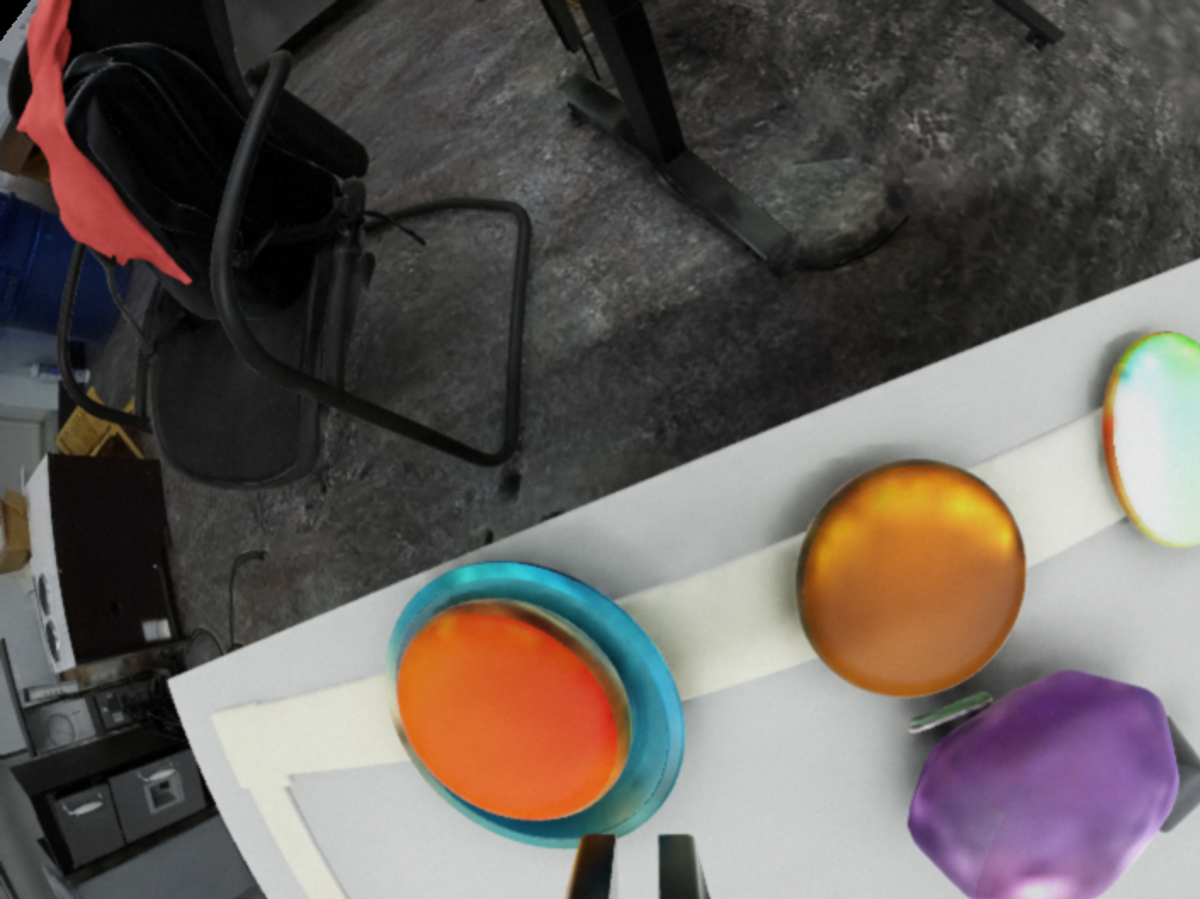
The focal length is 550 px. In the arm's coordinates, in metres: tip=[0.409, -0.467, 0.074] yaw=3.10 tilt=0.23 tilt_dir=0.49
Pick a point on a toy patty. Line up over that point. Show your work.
Toy patty: at (877, 573)
Where the gripper would land: (675, 770)
Error right in the image ≈ 0.052 m
Error up in the image ≈ 0.057 m
Image right, in the arm's axes = (cos(yaw), sin(yaw)) = (cos(3.10), sin(3.10)) = (-0.999, 0.042)
Image up, in the arm's axes = (-sin(yaw), cos(yaw)) = (-0.042, -0.999)
Move = error right × image right + error up × image up = 0.052 × (-0.999, 0.042) + 0.057 × (-0.042, -0.999) = (-0.054, -0.055) m
New position = tip + move = (0.409, -0.467) + (-0.054, -0.055) = (0.355, -0.522) m
Distance to move = √((-0.054)² + (-0.055)²) = 0.077 m
Lined up to begin with (within 0.02 m)? 0.077 ≥ 0.02, so no
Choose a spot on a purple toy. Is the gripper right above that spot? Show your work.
Purple toy: at (998, 789)
Where the gripper would land: (675, 770)
Error right in the image ≈ 0.083 m
Error up in the image ≈ 0.006 m (measured parallel to the ground, though from here the point appears below the landing spot)
Image right, in the arm's axes = (cos(yaw), sin(yaw)) = (cos(3.10), sin(3.10)) = (-0.999, 0.042)
Image up, in the arm's axes = (-sin(yaw), cos(yaw)) = (-0.042, -0.999)
Move = error right × image right + error up × image up = 0.083 × (-0.999, 0.042) + 0.006 × (-0.042, -0.999) = (-0.083, -0.003) m
New position = tip + move = (0.409, -0.467) + (-0.083, -0.003) = (0.326, -0.470) m
Distance to move = √((-0.083)² + (-0.003)²) = 0.083 m
Lined up (within 0.02 m)? 0.083 ≥ 0.02, so no
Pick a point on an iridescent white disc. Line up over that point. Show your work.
Iridescent white disc: at (1177, 442)
Where the gripper would land: (675, 770)
Error right in the image ≈ 0.158 m
Error up in the image ≈ 0.094 m
Image right, in the arm's axes = (cos(yaw), sin(yaw)) = (cos(3.10), sin(3.10)) = (-0.999, 0.042)
Image up, in the arm's axes = (-sin(yaw), cos(yaw)) = (-0.042, -0.999)
Move = error right × image right + error up × image up = 0.158 × (-0.999, 0.042) + 0.094 × (-0.042, -0.999) = (-0.162, -0.087) m
New position = tip + move = (0.409, -0.467) + (-0.162, -0.087) = (0.247, -0.554) m
Distance to move = √((-0.162)² + (-0.087)²) = 0.184 m
Lined up to begin with (within 0.02 m)? 0.184 ≥ 0.02, so no
